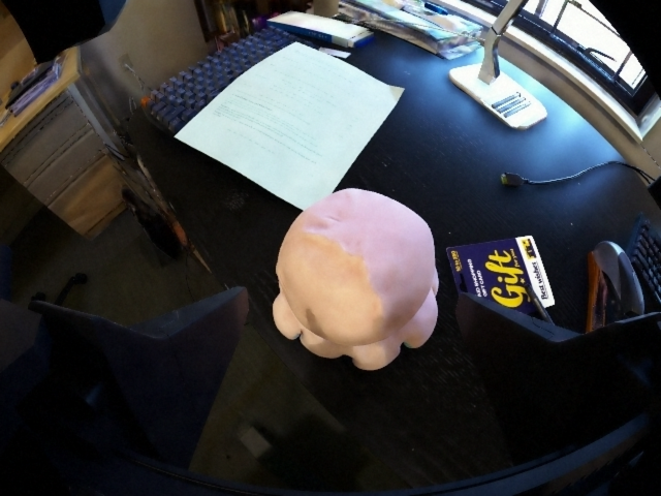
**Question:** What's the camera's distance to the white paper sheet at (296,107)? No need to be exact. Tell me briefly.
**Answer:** Depth: 36 cm.

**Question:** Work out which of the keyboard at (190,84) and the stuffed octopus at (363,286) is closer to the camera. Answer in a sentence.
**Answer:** It looks like the stuffed octopus is nearer.

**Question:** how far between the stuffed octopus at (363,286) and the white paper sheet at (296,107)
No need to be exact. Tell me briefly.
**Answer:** approx 30 cm

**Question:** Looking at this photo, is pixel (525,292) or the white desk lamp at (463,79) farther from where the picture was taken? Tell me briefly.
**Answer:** the white desk lamp at (463,79)

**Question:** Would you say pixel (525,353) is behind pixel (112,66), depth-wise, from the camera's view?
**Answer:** No.

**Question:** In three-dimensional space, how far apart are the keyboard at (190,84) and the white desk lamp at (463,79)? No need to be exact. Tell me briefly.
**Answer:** Roughly 48 cm in a straight line.

